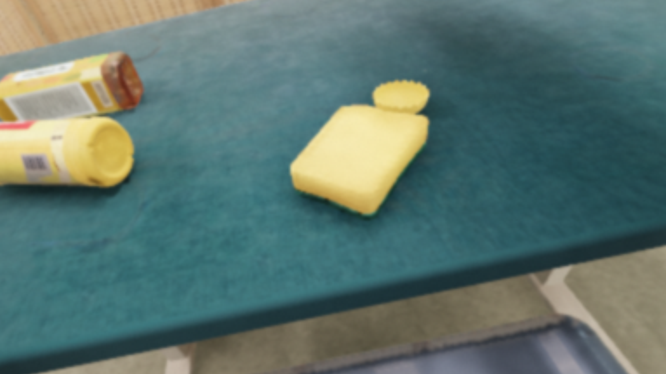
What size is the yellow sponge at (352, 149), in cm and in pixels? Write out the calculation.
Real size ≈ 7.5 cm
Endpoints: (322, 128), (399, 182)
Apparent size = √((399 - 322)² + (182 - 128)²) = 94 px
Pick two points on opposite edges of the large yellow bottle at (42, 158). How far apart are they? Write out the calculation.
Real size ≈ 5.5 cm
Endpoints: (42, 120), (42, 183)
Apparent size = 183 - 120 = 63 px
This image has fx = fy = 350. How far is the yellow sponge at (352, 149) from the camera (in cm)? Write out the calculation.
Depth = focal length · real size / apparent size = 350 · 7.5 / 94 = 27.9 cm
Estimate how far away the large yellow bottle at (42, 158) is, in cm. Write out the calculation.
Depth = focal length · real size / apparent size = 350 · 5.5 / 63 = 30.6 cm
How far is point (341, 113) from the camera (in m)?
0.296
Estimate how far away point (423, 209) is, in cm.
23.9
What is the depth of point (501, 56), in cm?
37.7
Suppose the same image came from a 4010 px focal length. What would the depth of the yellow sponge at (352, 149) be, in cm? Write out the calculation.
Depth = focal length · real size / apparent size = 4010 · 7.5 / 94 = 319.9 cm
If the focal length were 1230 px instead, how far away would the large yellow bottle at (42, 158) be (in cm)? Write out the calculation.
Depth = focal length · real size / apparent size = 1230 · 5.5 / 63 = 107.4 cm
